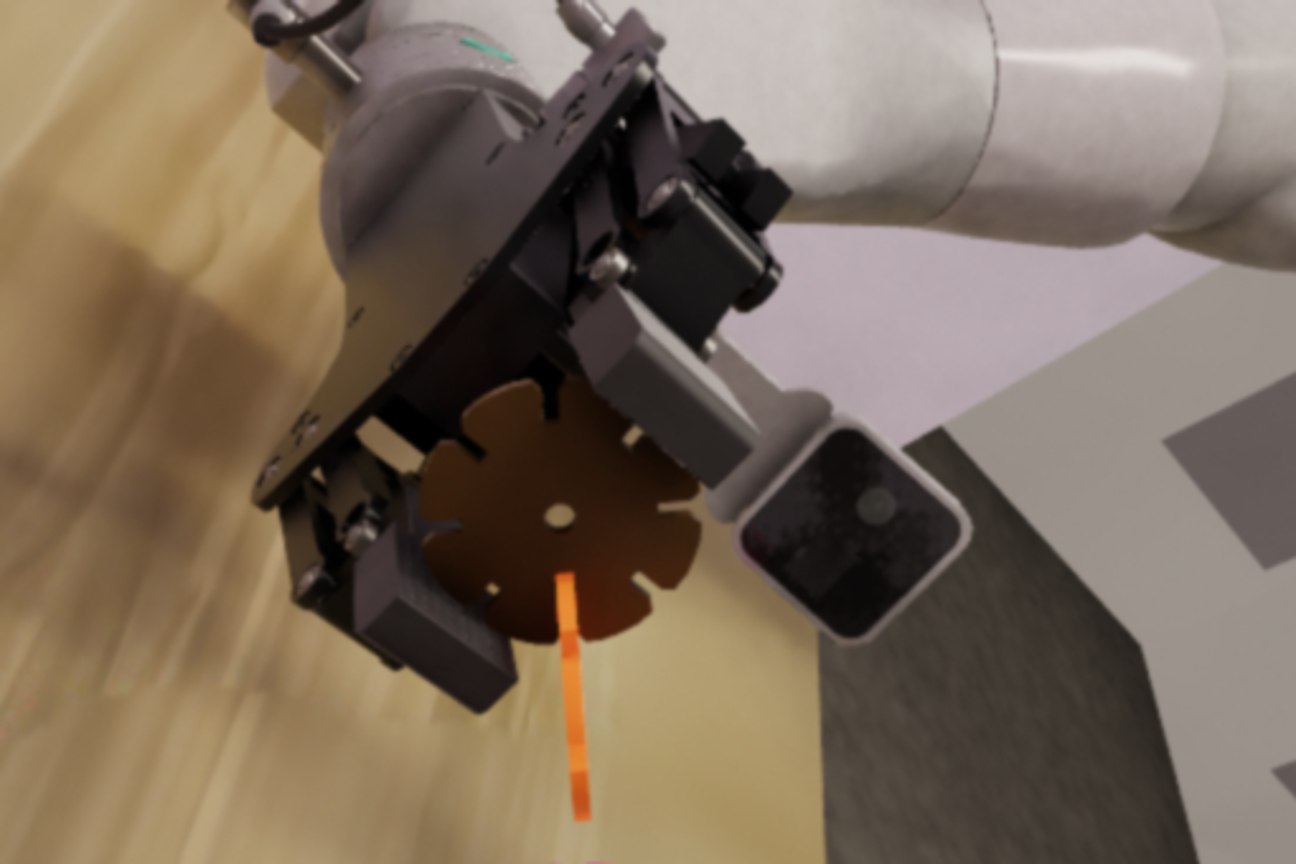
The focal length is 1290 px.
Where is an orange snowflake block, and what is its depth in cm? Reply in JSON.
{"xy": [578, 773], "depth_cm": 14.4}
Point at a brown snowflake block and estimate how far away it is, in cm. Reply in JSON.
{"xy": [501, 486], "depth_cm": 14.5}
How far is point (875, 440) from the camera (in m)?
0.29
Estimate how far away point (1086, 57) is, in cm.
39.1
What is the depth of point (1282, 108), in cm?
41.7
